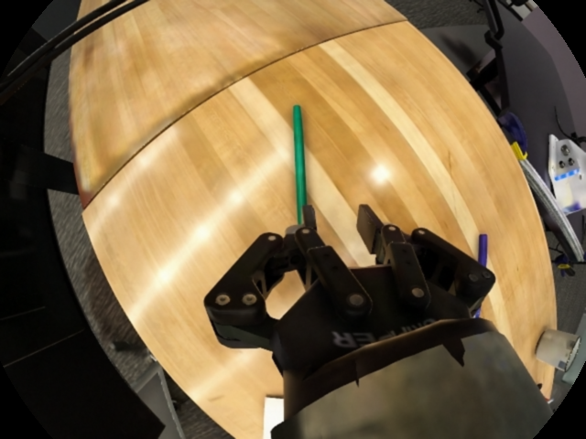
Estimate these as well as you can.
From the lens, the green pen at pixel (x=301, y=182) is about 20 centimeters away.
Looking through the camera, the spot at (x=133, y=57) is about 23 centimeters away.
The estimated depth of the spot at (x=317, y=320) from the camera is 7 centimeters.
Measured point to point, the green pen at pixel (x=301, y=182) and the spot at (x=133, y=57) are 35 centimeters apart.
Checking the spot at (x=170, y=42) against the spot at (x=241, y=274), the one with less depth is the spot at (x=241, y=274).
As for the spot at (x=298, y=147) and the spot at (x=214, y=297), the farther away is the spot at (x=298, y=147).
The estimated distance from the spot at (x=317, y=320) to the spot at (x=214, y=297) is 4 centimeters.
